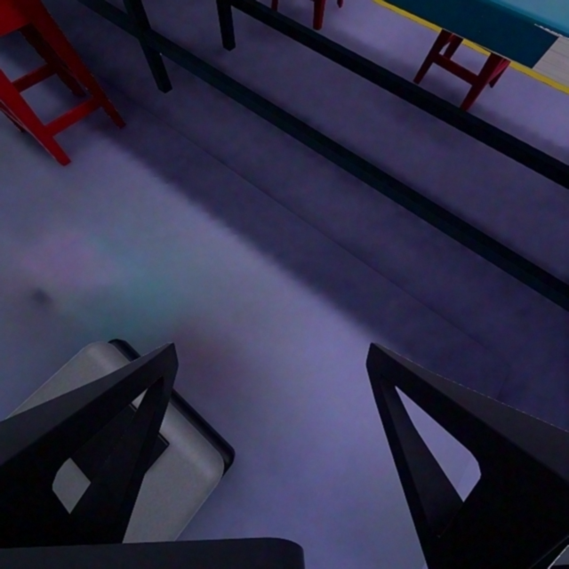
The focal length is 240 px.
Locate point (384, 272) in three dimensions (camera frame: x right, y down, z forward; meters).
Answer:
(0.383, -0.046, 0.938)

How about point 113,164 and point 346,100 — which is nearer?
point 113,164

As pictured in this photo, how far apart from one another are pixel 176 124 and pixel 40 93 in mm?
674

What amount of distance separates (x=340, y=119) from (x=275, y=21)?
483 millimetres

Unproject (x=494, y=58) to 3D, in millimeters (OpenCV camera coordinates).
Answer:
(913, -983, 1064)

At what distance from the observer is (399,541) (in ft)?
2.20

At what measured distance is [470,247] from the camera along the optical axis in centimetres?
76.1

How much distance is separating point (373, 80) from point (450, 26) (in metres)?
1.01

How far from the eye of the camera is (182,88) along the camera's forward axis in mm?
1221

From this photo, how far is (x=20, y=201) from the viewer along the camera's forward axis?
965 millimetres

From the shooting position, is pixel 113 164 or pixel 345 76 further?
pixel 345 76

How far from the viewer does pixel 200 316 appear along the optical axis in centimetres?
84.9

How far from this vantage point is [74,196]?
98.3cm

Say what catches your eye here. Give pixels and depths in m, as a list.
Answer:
- red stool (55,44): 0.816 m

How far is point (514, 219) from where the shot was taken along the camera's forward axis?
41.35 inches

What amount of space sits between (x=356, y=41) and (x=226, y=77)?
102.4cm

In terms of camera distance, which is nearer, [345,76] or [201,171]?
[201,171]

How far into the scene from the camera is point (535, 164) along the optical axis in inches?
34.40
